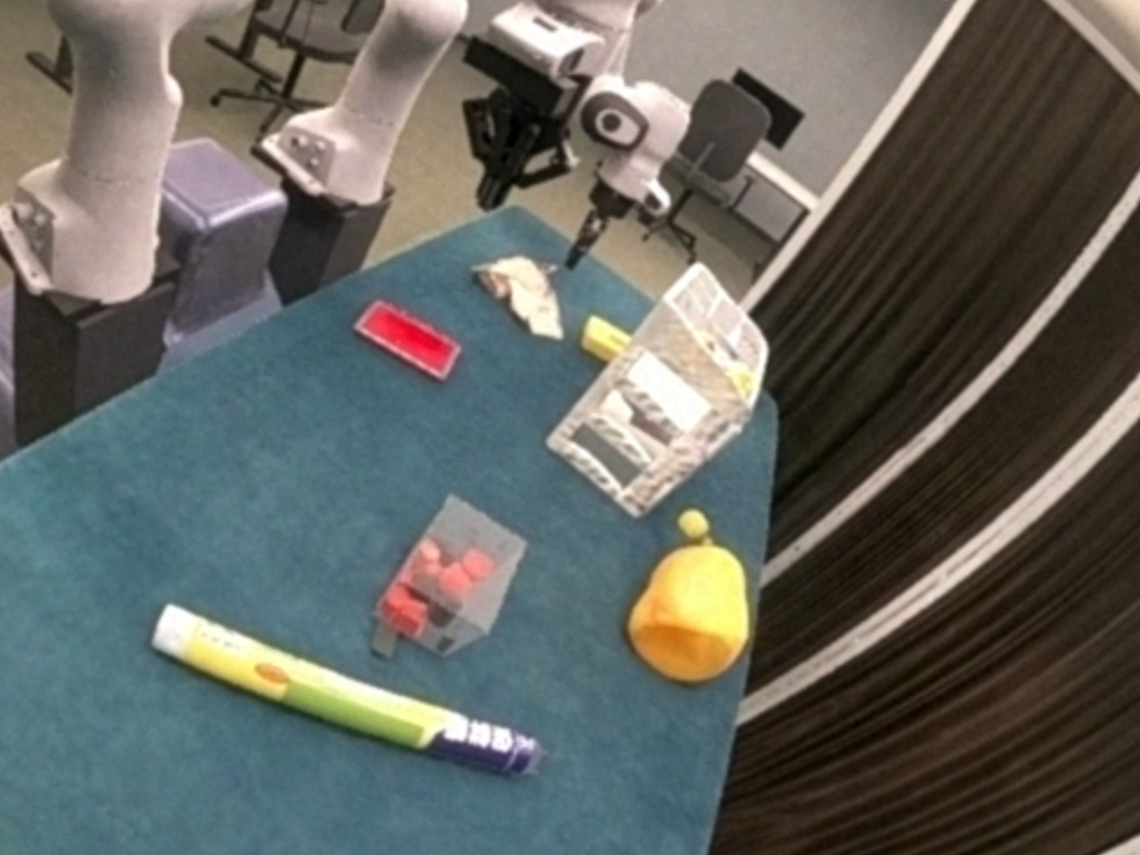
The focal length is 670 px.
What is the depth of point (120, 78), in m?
0.483
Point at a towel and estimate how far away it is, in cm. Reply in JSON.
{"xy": [515, 279], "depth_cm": 105.7}
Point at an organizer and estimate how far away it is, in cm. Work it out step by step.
Location: (643, 442)
Edge pixels: (619, 351), (730, 441)
Size in pixels = sqrt((730 - 619)**2 + (441 - 351)**2) = 143 px
Physical size ~ 16.5 cm
Depth = focal length * physical size / size in pixels = 670 * 16.5 / 143 = 77.3 cm
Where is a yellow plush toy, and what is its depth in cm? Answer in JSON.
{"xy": [711, 601], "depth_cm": 61.4}
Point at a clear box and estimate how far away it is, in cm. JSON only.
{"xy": [435, 578], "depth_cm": 50.8}
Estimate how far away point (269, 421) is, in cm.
64.7
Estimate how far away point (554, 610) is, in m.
0.634
